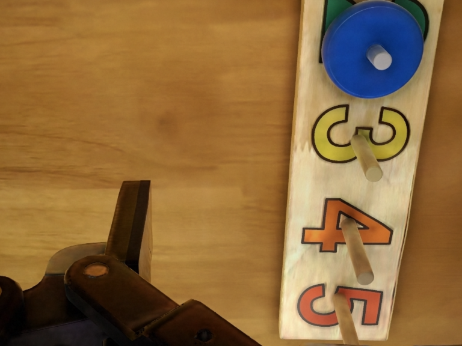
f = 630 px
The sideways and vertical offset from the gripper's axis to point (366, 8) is 3.4cm to the right and 3.4cm up.
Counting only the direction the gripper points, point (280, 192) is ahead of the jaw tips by 10.6cm.
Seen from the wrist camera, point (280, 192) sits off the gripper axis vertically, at 5.6cm down.
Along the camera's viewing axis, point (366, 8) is 23.3cm out.
